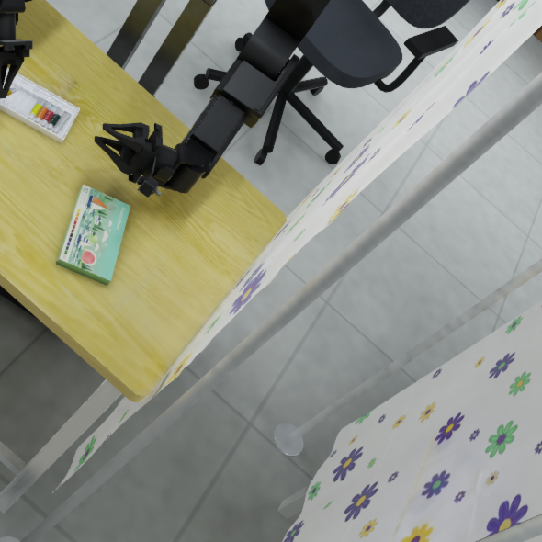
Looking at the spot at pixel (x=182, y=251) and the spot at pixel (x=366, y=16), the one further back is the spot at pixel (x=366, y=16).
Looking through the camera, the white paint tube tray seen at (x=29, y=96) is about 160 centimeters away.
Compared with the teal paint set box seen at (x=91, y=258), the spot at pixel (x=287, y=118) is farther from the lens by 183 centimeters.
